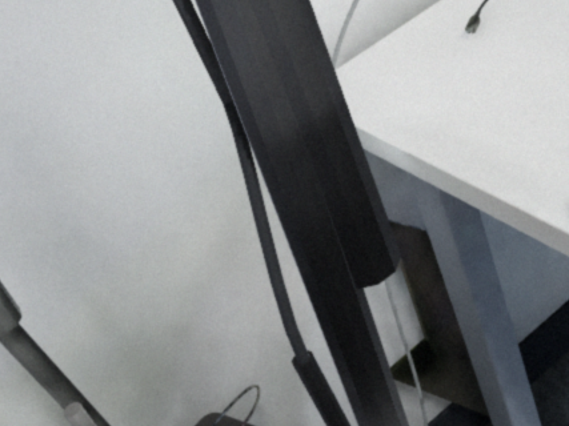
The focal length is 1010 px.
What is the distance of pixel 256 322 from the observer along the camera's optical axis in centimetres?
131.5

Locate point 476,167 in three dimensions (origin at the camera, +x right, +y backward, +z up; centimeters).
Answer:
(19.1, -99.4, 4.5)

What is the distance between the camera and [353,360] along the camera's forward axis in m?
0.525

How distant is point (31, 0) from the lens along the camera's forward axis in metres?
1.014

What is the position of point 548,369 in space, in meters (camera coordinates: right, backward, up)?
(0.456, -1.711, -0.271)

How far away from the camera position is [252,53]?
0.419m

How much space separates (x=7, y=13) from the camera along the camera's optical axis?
3.301 ft

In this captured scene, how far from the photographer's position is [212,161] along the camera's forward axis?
3.912ft

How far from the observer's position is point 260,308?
1310mm

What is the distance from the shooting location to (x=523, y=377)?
1.428m

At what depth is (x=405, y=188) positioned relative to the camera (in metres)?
1.379
